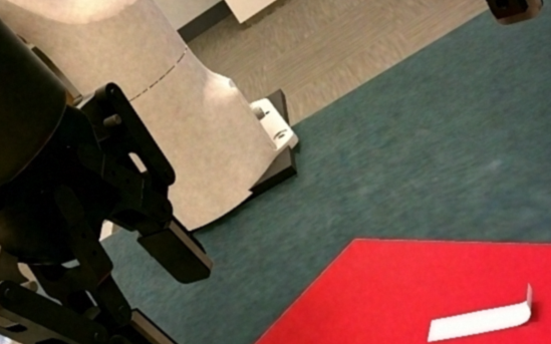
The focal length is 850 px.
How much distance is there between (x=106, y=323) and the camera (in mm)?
369

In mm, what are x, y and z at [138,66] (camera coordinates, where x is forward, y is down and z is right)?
(768, -95, -124)

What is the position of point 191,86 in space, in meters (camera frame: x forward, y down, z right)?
(0.798, -0.080, -0.079)

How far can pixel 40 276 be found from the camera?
373 millimetres

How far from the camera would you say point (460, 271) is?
54.4cm

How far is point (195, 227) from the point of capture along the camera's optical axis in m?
0.827

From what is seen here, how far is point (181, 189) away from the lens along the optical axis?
2.675 ft

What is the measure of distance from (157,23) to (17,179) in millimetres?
456

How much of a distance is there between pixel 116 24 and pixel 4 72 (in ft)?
1.449

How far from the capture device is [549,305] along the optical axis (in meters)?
0.473

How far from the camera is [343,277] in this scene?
606mm

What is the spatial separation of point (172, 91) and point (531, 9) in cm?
43.7

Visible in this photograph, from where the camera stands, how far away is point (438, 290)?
0.536 meters

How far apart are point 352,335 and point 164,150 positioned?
329mm
